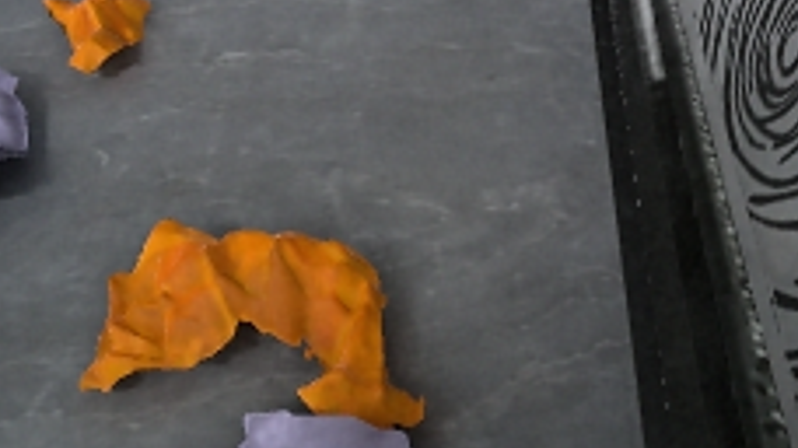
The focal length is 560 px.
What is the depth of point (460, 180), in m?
0.195
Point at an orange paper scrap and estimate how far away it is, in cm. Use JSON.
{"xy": [190, 309], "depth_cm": 15.2}
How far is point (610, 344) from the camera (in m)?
0.160
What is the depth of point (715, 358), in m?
0.205
